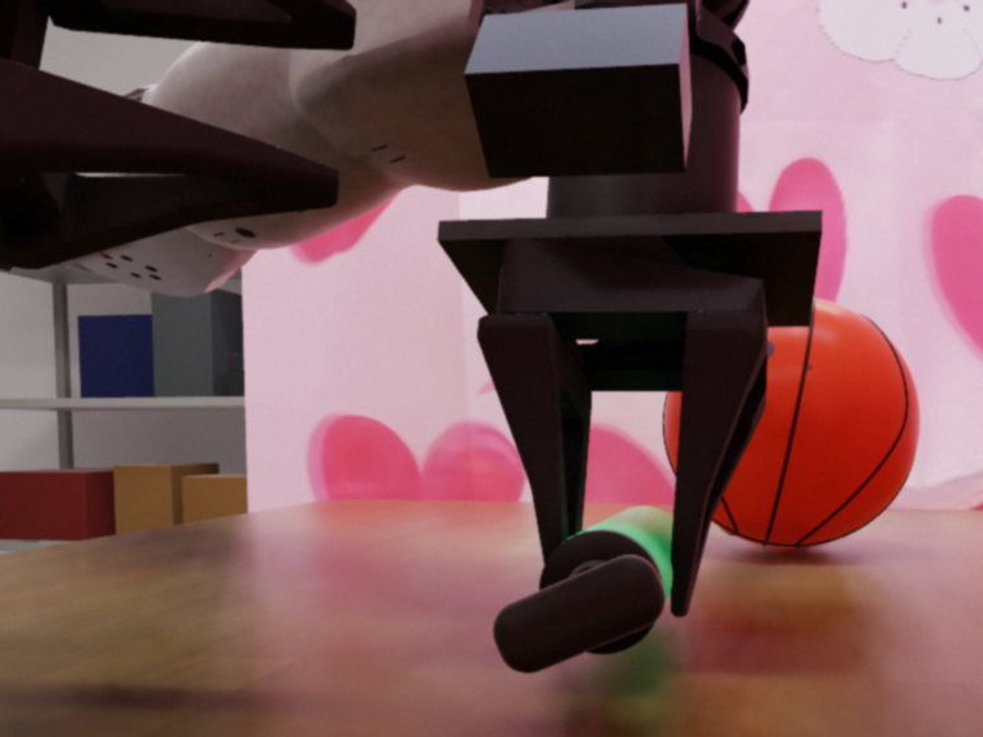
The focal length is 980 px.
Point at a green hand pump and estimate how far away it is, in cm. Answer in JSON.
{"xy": [575, 605], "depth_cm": 19.4}
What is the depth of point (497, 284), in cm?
29.2
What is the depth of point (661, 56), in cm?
18.7
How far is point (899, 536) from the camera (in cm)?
56.8
